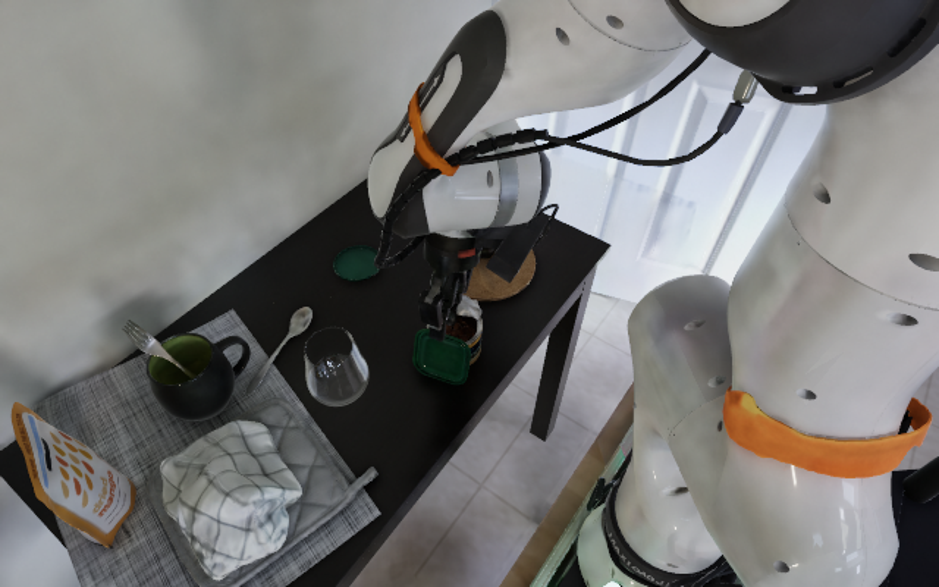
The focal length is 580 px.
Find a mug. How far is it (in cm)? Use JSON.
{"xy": [175, 398], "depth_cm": 77.0}
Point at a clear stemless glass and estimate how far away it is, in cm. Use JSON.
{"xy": [329, 355], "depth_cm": 88.3}
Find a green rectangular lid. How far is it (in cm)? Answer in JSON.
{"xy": [448, 369], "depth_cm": 88.3}
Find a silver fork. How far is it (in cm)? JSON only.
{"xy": [159, 351], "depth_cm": 79.2}
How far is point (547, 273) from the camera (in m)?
1.045
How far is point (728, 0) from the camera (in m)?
0.213
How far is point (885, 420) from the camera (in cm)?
32.0
